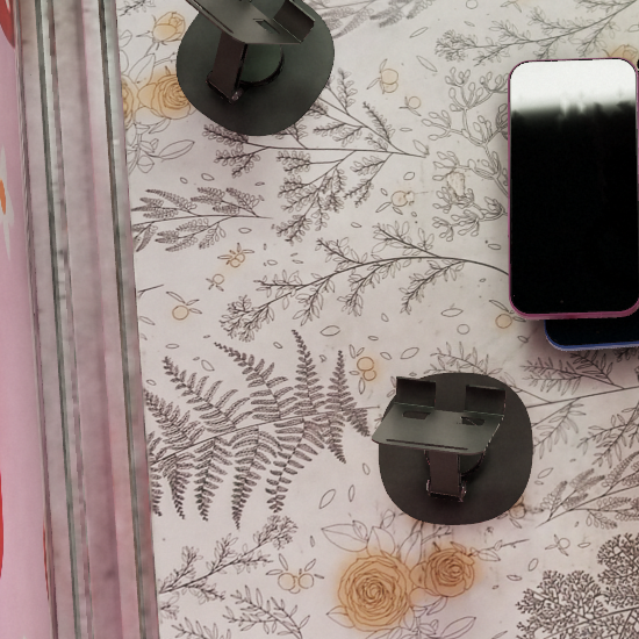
Depth to the dark phone stand at [430, 447], please. Give it in feet. Answer in JSON.
=> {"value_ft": 5.3}
Does the dark phone stand at [430, 447] fit in 0.42 ft of space side to side? Answer in JSON.
=> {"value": true}
